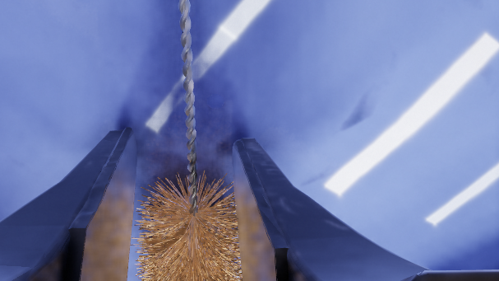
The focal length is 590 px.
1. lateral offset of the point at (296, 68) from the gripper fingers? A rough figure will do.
1 inch right.
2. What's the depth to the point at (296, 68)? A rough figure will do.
Approx. 6 inches.
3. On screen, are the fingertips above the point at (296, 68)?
No.
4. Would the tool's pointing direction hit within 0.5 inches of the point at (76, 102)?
No.
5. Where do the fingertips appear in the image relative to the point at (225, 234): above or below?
The fingertips appear above the point at (225, 234) in the image.
